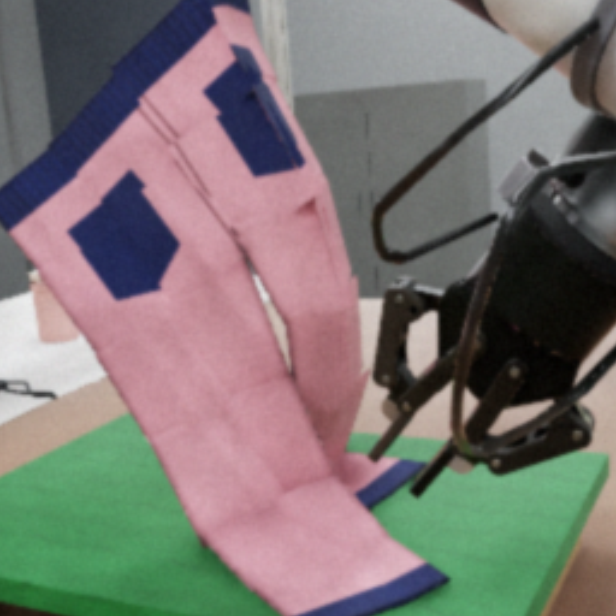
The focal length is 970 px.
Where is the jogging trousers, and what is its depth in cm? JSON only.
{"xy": [145, 145], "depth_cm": 73.3}
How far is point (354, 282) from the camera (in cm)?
81.4
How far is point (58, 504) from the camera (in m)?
0.83
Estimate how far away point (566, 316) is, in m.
0.47
